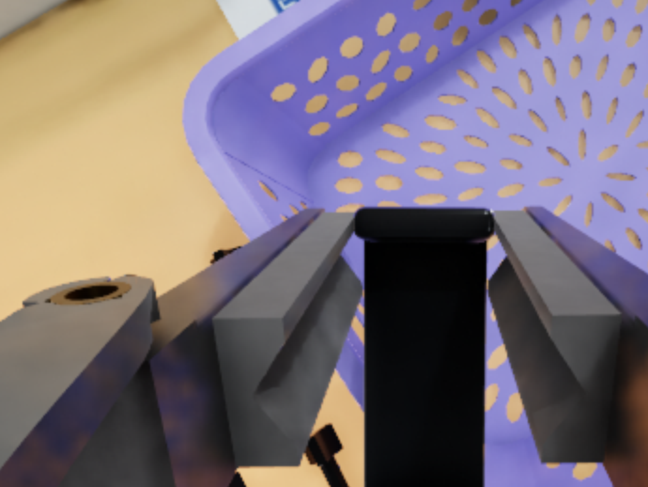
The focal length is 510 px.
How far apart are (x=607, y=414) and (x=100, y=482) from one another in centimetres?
5.2

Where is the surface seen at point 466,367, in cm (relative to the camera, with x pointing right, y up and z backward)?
(3.5, -3.0, -11.6)

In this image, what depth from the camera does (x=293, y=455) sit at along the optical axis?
0.06m

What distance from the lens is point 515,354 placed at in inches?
2.95

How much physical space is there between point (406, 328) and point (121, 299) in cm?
8.3

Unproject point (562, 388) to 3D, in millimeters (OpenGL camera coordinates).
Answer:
(30, -18, -56)

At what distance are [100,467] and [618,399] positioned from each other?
0.05 m

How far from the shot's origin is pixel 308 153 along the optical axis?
22.1 centimetres

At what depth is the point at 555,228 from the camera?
0.08 metres

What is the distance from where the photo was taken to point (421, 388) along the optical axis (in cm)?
11.9

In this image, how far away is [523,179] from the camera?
0.671ft

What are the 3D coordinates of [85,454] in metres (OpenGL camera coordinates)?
(-0.020, -0.019, -0.048)

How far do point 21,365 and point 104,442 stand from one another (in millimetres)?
15

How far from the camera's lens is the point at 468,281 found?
0.12 meters

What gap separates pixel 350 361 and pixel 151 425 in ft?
0.35

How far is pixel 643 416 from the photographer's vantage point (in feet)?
0.14

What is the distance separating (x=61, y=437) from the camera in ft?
0.10
